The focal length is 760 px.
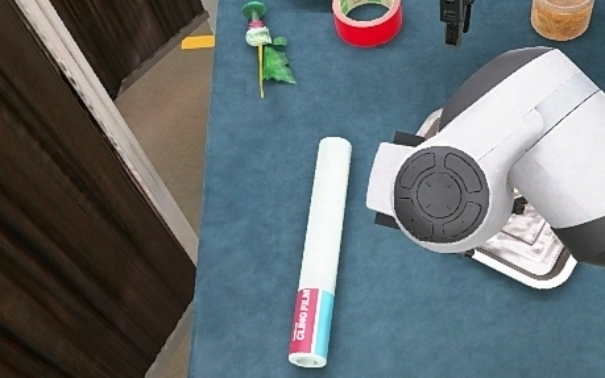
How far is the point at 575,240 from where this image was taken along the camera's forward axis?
0.538 m

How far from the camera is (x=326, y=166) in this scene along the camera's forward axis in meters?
0.977

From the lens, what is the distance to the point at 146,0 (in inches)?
70.21

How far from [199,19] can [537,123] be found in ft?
5.010

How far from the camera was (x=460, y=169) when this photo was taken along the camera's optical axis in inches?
20.15

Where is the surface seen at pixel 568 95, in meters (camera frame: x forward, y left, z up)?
(0.529, -0.189, 0.067)

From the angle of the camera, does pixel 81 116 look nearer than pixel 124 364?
Yes

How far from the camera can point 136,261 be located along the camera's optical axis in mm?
1303

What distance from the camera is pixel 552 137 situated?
525 millimetres

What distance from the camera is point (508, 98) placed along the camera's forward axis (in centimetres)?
53.2

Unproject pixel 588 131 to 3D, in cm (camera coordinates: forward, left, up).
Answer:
(52.0, -20.0, 4.1)

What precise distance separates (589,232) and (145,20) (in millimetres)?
1480

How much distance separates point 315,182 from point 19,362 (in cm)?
52.4

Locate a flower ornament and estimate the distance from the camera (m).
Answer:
(257, 9), 1.171 m

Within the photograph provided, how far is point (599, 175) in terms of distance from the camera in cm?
51.5

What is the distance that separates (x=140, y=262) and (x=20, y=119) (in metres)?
0.426

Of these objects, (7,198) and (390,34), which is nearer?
(7,198)

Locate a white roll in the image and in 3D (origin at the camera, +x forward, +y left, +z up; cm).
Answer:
(320, 275), at (90.1, -2.2, -10.3)

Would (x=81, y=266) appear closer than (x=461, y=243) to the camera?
No
